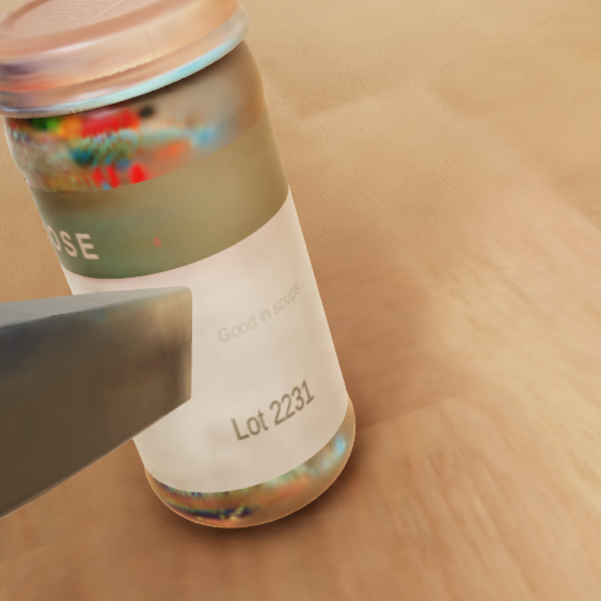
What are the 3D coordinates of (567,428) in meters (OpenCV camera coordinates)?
(0.057, 0.027, 0.232)

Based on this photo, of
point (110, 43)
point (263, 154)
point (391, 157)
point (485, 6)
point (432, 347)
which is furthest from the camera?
point (485, 6)

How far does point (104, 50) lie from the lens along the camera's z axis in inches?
6.81

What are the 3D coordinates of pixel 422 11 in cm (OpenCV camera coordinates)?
(5.8, -13.7, 51.6)

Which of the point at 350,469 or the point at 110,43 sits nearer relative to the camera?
the point at 110,43

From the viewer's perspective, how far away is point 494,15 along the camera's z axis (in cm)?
48.3

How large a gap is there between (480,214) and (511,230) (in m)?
0.02

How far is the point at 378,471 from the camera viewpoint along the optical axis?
0.23m

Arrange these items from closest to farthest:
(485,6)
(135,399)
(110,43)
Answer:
(135,399), (110,43), (485,6)

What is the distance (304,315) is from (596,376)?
0.07m

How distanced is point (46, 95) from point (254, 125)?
0.04 metres

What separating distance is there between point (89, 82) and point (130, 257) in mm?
32

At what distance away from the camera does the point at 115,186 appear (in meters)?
0.18

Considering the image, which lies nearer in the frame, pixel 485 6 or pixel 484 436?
pixel 484 436

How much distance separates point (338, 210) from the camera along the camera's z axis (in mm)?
352

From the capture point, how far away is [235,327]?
0.20 metres

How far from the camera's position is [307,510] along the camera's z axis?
9.05 inches

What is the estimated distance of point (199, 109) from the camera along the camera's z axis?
18.3 cm

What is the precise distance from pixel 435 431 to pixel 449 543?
0.04 m

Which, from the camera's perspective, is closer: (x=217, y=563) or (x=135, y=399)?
(x=135, y=399)

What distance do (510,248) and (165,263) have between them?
5.46 inches

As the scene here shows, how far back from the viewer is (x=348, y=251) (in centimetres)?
32.6

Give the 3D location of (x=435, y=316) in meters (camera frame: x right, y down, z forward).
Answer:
(0.035, 0.004, 0.283)
